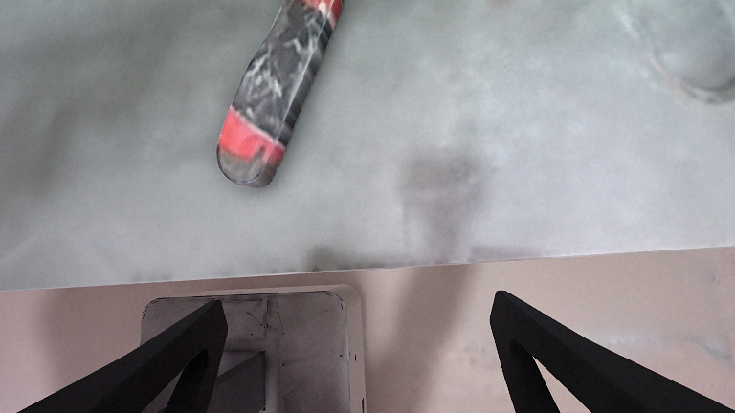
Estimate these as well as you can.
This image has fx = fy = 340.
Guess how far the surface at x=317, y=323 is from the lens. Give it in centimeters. approx. 74.3 centimeters
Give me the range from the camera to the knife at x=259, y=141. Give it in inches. approx. 8.2 inches
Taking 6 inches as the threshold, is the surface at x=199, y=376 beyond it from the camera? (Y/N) N
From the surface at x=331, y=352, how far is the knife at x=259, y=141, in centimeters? approx. 62.9 centimeters
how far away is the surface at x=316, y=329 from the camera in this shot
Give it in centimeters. approx. 74.1 centimeters
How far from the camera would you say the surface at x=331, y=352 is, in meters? approx. 0.729 meters
